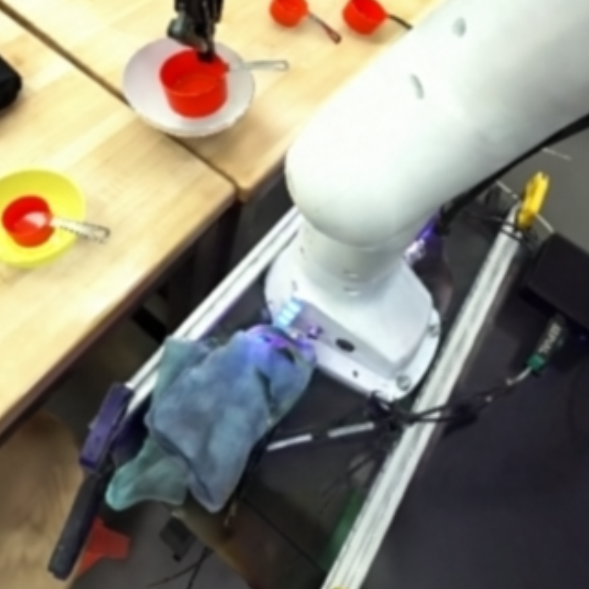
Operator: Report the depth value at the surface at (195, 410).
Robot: 585mm
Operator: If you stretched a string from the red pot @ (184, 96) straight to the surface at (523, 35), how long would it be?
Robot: 472mm
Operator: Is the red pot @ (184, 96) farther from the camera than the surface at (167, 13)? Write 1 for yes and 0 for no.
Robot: 0
